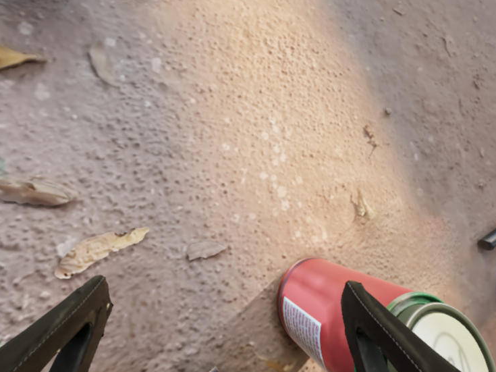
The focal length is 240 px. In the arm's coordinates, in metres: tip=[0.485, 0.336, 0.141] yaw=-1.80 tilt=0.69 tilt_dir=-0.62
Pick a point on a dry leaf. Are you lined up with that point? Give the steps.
Dry leaf: pixel (92, 245)
Spot straight below the gripper: (183, 236)
Gap right in the picture ≈ -0.077 m
Gap up in the picture ≈ -0.006 m
Picture right, in the arm's axes = (cos(yaw), sin(yaw)) = (cos(-1.80), sin(-1.80)) = (-0.227, -0.974)
Picture up, in the arm's axes = (-sin(yaw), cos(yaw)) = (0.974, -0.227)
Move = gap right × picture right + gap up × picture up = -0.077 × (-0.227, -0.974) + (-0.006) × (0.974, -0.227) = (0.012, 0.076) m
Target = tip + move = (0.485, 0.336) + (0.012, 0.076) = (0.497, 0.412) m
Length of the move = √(0.012² + 0.076²) = 0.077 m
Lined up (within 0.02 m)? 0.077 ≥ 0.02, so no
